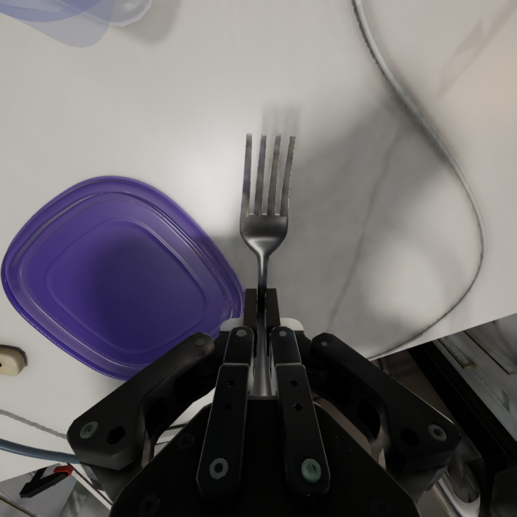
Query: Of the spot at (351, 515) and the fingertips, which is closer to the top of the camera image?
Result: the fingertips
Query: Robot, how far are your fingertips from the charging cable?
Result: around 0.148 metres
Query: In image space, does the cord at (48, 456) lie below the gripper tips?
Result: yes
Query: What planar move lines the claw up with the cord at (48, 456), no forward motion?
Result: left: 0.223 metres; down: 0.211 metres
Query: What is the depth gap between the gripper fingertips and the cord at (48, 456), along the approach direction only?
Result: around 0.015 metres
